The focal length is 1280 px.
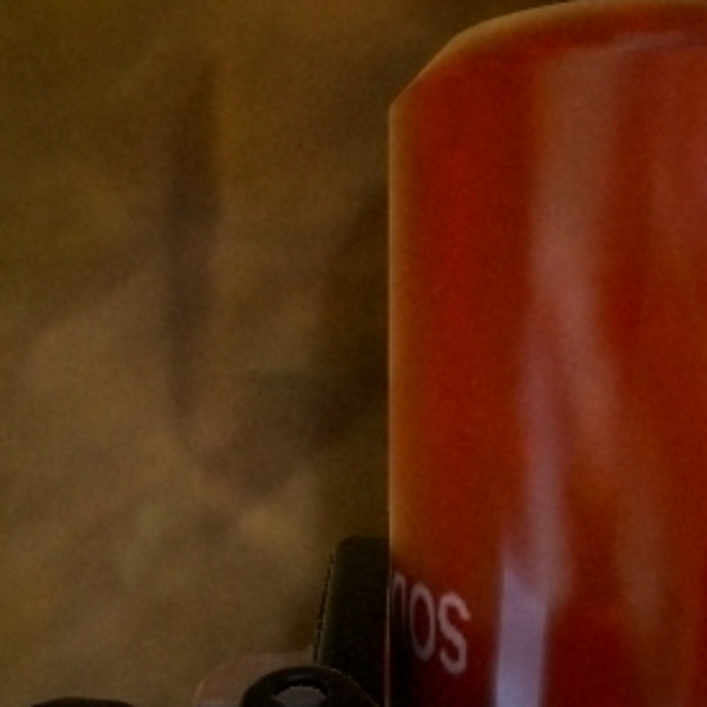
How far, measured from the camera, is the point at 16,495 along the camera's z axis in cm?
16.2

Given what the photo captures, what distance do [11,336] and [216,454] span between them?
3.4cm

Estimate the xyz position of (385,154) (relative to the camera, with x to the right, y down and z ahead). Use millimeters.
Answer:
(4, -27, 173)

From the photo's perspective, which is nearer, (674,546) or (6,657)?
(674,546)

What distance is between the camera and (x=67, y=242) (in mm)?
159

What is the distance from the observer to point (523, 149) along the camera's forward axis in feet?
0.400

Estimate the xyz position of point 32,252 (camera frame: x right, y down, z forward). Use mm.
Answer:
(-39, -12, 156)

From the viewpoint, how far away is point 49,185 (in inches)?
6.09

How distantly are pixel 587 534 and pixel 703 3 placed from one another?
0.168 ft

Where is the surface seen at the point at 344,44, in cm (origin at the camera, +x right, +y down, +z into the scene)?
(-0.1, -4.0, 16.4)

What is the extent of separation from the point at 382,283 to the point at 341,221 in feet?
0.036

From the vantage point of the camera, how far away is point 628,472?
0.387ft

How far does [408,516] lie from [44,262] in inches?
2.20

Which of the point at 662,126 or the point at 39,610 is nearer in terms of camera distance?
the point at 662,126

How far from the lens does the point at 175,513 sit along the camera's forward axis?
17.4cm

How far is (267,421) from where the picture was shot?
0.179 meters

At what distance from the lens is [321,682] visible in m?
0.119

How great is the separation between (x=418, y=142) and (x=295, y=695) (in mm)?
57

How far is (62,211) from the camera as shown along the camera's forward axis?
0.515ft

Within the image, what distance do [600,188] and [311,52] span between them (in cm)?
5.8
